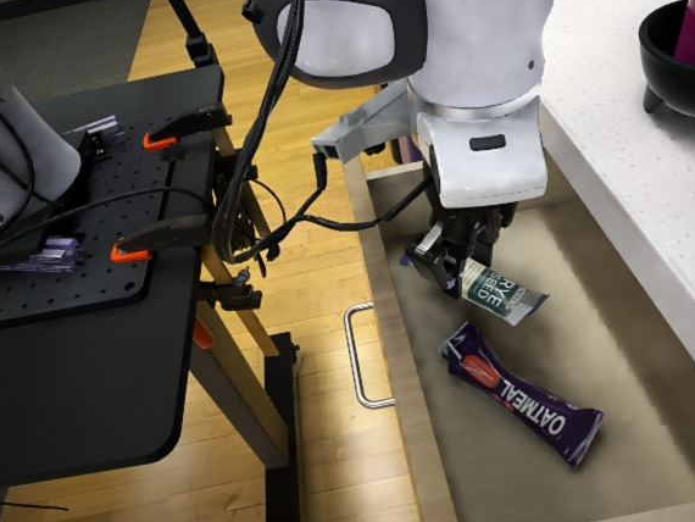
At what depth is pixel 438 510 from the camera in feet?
0.946

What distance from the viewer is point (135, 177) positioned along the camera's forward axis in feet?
1.915

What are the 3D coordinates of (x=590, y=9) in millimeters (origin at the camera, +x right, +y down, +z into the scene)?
(264, -273, 557)

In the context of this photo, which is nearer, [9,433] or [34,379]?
[9,433]

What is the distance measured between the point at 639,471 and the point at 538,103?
29.5 centimetres

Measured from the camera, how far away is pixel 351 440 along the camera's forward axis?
1.159 metres

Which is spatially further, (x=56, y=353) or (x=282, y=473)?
(x=282, y=473)

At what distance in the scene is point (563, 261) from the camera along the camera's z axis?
542 mm

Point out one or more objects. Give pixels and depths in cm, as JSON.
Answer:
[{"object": "purple snack bar", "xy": [550, 423], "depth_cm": 40.9}, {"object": "rye seed snack bar", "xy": [522, 301], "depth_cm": 46.9}]

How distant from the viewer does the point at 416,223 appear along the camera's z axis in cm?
59.1

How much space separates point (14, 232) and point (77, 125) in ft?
0.906

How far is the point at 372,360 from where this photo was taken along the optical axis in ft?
4.232

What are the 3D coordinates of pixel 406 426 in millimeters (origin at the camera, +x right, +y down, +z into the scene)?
(38, 106, 324)

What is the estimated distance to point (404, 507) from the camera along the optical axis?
1.047 meters

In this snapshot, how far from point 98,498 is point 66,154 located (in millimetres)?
943

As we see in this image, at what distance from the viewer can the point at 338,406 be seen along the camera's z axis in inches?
48.04

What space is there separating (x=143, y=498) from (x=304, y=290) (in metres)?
0.653

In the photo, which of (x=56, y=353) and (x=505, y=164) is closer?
(x=505, y=164)
